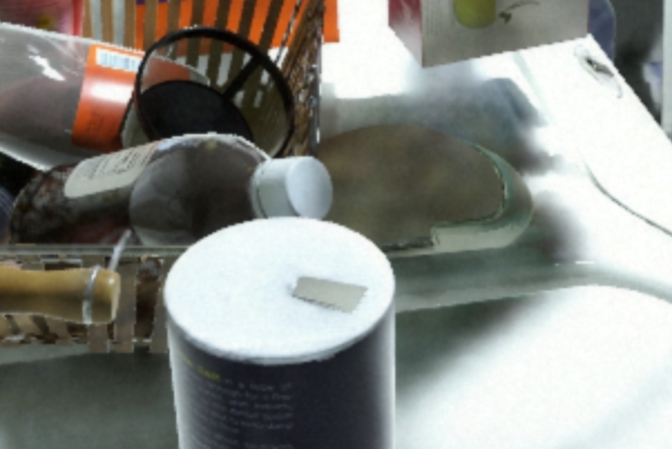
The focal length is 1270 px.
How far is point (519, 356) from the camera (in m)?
0.636
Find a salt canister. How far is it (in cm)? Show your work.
Position in the image: (318, 389)
Edges: (172, 364), (395, 364)
Apparent span = 395 - 172 = 223 px
Physical span ~ 8.2 cm
Distance from the camera = focal length * physical span / apparent span = 1270 * 8.2 / 223 = 46.7 cm
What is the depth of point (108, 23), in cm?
82.9
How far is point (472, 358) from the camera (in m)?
0.635
